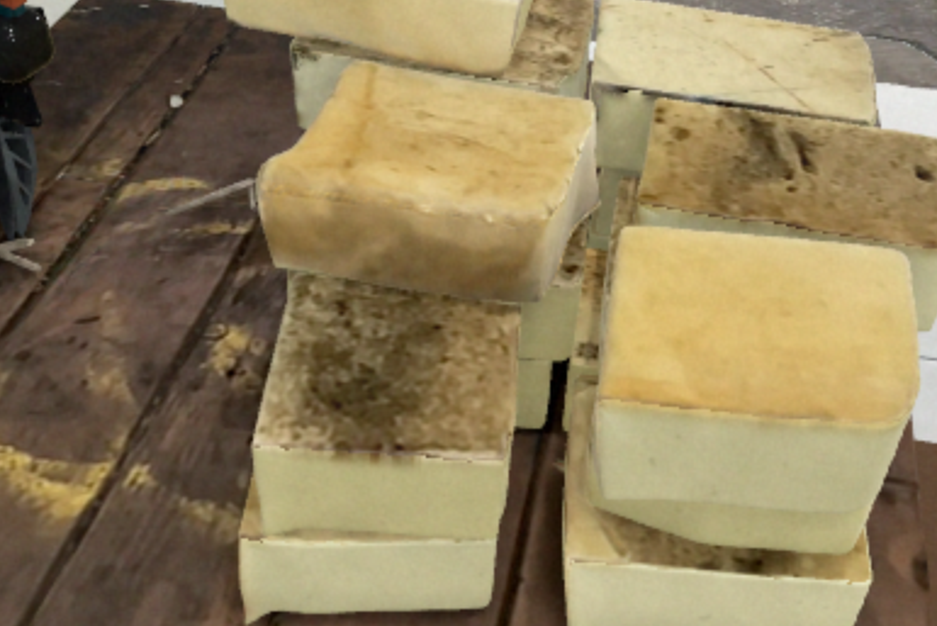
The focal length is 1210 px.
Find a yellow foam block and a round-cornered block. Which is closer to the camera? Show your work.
Yellow foam block: pixel (475, 203), depth ≈ 50.5 cm
Round-cornered block: pixel (702, 395), depth ≈ 42.7 cm
Compare the depths: 42.7 < 50.5
Closer to the camera: round-cornered block
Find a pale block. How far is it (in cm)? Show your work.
Position in the image: (765, 59)
Endpoints: (591, 79), (876, 113)
Apparent size = √((876 - 591)² + (113 - 79)²) = 287 px
Physical size ≈ 13.8 cm
Depth = focal length × physical size / apparent size = 1210 × 13.8 / 287 = 58.2 cm
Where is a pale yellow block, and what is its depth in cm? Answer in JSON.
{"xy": [604, 593], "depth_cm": 49.9}
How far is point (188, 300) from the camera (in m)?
0.664
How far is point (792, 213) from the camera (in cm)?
51.7
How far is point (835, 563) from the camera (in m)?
0.496
